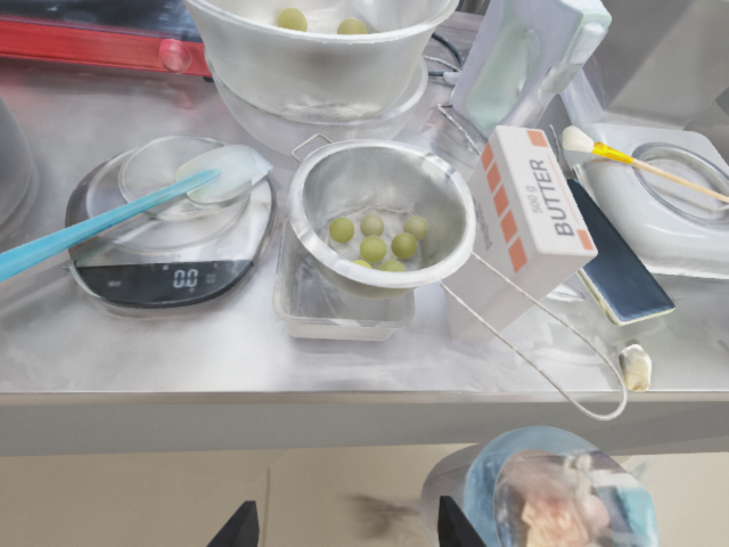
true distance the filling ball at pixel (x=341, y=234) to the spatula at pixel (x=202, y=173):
15.8 centimeters
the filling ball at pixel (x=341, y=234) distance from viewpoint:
26.7 centimeters
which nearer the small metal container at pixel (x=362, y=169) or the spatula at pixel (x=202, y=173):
the small metal container
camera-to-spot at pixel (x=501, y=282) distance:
24.5 centimeters
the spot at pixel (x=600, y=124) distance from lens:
47.0 centimeters
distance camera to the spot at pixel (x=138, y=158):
34.6 centimeters
